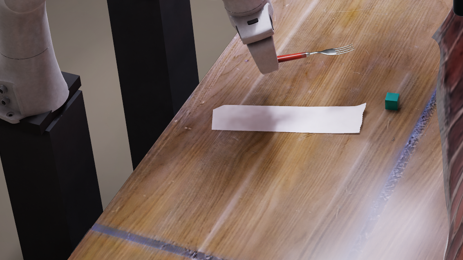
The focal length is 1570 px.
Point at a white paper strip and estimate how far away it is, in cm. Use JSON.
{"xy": [247, 121], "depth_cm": 317.2}
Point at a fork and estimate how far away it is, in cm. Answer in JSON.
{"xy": [291, 57], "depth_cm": 312.8}
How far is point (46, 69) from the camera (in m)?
3.18
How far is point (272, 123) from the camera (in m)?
3.16
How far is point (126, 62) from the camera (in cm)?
372.6
